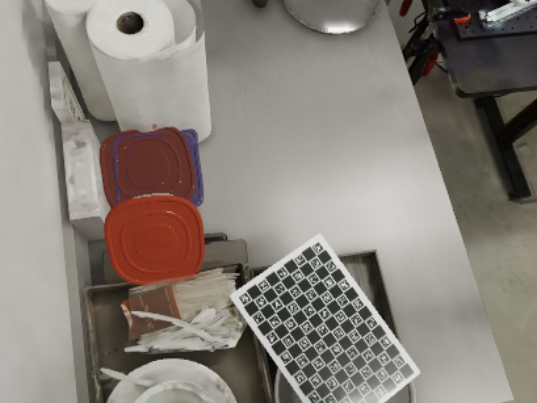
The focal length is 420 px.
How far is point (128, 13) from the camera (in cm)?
64.1
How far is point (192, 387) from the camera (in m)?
0.659
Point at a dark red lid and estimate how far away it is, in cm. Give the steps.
Location: (160, 175)
Edges: (101, 171), (191, 160)
Size in the image = √((191 − 101)² + (171 − 160)²) = 91 px
Actual size ≈ 16.8 cm
Distance = focal length × actual size ÷ size in the image = 420 × 16.8 ÷ 91 = 77.5 cm
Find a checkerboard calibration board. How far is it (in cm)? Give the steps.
Location: (332, 330)
Edges: (280, 370), (372, 304)
Size in the image = √((372 − 280)² + (370 − 304)²) = 113 px
Actual size ≈ 19.9 cm
Distance = focal length × actual size ÷ size in the image = 420 × 19.9 ÷ 113 = 74.0 cm
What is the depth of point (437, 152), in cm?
202.2
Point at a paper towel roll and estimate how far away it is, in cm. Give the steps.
Location: (149, 76)
Edges: (96, 60), (204, 52)
Size in the image = √((204 − 96)² + (60 − 52)²) = 108 px
Actual size ≈ 16.9 cm
Distance = focal length × actual size ÷ size in the image = 420 × 16.9 ÷ 108 = 65.7 cm
